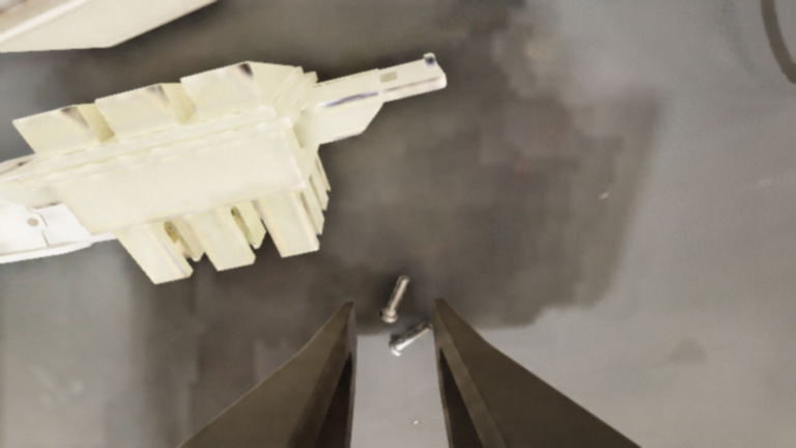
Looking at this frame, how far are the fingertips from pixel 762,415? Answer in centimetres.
17.3
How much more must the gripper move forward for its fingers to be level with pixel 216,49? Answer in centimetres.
0.7
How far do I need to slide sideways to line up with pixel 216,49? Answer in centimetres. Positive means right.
-4.2
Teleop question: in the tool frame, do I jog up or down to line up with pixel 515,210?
up
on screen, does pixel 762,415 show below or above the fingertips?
Below.
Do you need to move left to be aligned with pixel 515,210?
No.
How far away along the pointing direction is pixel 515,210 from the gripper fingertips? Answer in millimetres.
7
